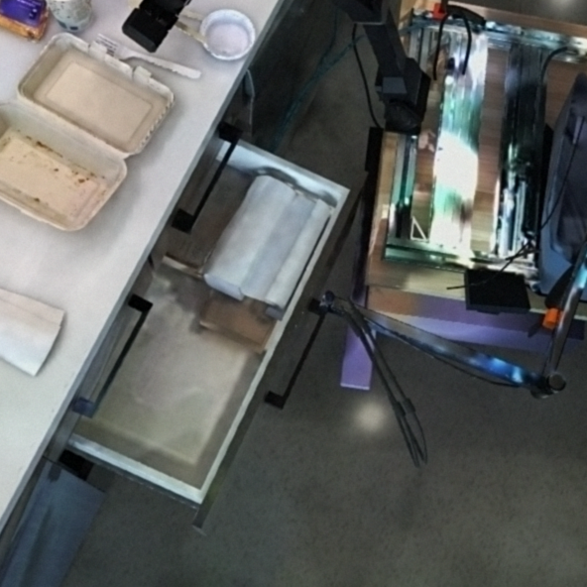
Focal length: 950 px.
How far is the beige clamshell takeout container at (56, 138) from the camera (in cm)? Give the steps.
Actual size ~ 22.4 cm
Edge pixels: (17, 93), (123, 178)
Size in pixels = sqrt((123 - 17)**2 + (178 - 93)**2) = 136 px
Depth = focal length * actual size / size in pixels = 950 * 22.4 / 136 = 156.5 cm
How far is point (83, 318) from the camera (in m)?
1.492
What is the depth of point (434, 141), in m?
1.779
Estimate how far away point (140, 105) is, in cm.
158.5
